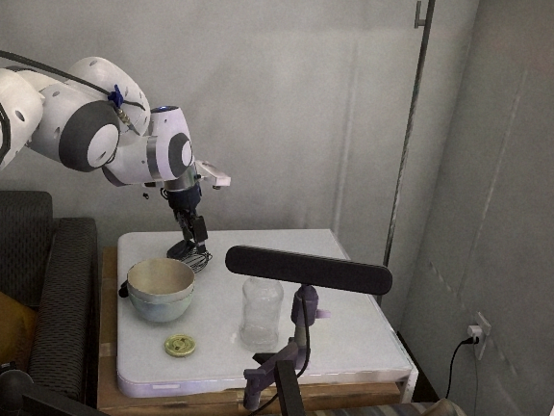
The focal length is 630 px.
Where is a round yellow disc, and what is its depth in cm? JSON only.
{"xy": [181, 346], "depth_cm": 130.6}
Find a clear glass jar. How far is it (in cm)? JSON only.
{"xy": [255, 335], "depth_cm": 130.2}
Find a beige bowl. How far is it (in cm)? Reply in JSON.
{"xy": [158, 274], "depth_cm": 144.7}
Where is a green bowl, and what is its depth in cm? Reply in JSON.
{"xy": [175, 308], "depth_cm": 134.1}
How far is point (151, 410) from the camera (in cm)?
122.6
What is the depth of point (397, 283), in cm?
221.2
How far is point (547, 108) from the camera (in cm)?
148.1
